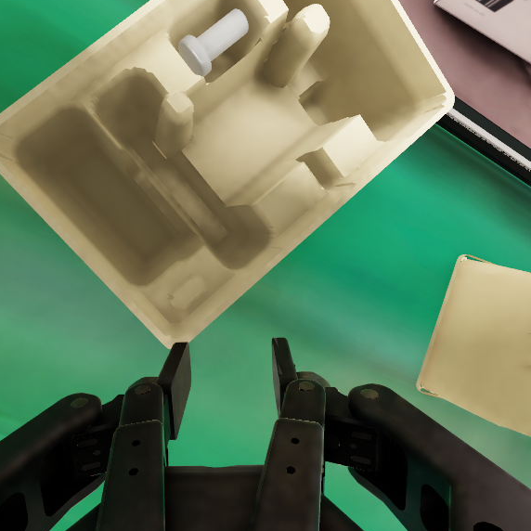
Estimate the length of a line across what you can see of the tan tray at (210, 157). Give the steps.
Real size ≈ 14.1 cm
Edge pixels: (136, 10), (324, 221)
Size in the image = √((324 - 136)² + (221 - 10)²) = 283 px
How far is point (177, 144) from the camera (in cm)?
23.7
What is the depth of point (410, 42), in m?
0.20
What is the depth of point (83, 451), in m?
0.10
